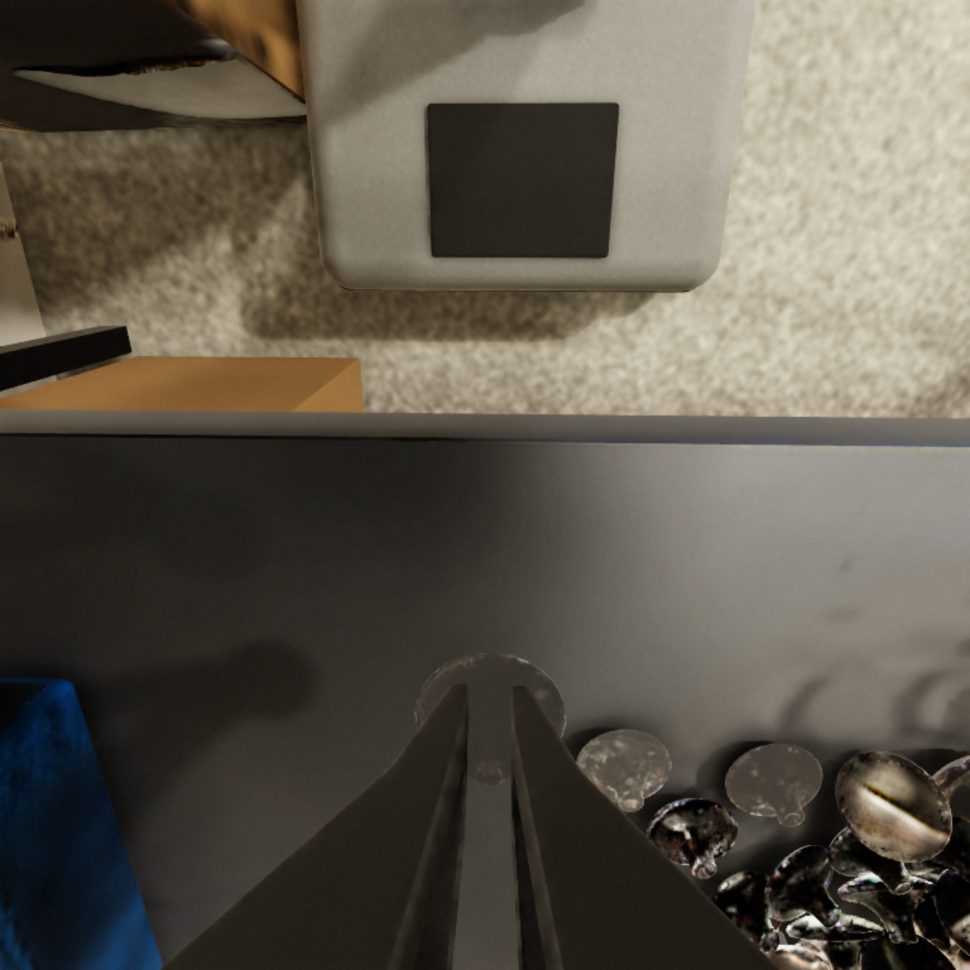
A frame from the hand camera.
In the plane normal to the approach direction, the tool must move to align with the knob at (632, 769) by forty-three millimetres to the right and sixty-eight millimetres down.
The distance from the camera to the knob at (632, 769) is one hundred eighty-four millimetres.
